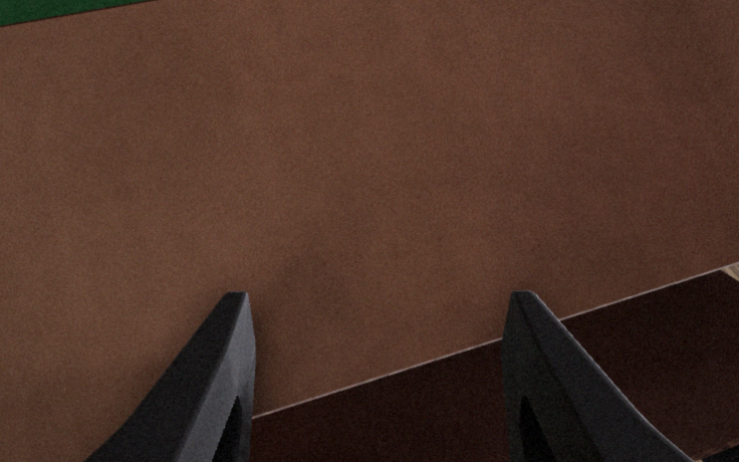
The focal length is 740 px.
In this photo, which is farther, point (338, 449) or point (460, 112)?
point (338, 449)

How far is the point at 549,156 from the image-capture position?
5.48 inches

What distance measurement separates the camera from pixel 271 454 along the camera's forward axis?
23.7cm

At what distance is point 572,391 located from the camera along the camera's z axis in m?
0.083

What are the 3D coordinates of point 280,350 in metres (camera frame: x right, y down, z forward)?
(-0.014, 0.019, 0.118)

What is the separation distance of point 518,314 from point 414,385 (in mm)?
161

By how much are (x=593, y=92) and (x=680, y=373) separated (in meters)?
0.143

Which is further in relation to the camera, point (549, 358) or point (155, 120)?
point (155, 120)

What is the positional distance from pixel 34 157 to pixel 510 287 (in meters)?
0.084

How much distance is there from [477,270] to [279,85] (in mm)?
49

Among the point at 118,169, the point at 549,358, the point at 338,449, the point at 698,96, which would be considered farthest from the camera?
the point at 338,449

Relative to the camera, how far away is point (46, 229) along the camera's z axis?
12.0cm

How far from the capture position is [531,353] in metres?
0.095

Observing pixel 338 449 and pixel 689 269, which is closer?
pixel 689 269

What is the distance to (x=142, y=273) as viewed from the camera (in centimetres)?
11.9

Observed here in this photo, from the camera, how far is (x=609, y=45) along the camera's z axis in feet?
0.495

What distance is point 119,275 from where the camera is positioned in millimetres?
119

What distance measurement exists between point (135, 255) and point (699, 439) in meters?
0.183

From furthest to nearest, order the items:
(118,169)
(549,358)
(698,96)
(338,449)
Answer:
1. (338,449)
2. (698,96)
3. (118,169)
4. (549,358)

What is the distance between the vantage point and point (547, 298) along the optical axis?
12.9cm

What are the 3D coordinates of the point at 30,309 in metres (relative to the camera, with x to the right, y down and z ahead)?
(-0.053, 0.012, 0.115)

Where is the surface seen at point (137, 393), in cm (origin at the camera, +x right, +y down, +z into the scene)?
(-3.5, 2.5, 11.3)

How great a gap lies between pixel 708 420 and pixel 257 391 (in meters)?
0.172
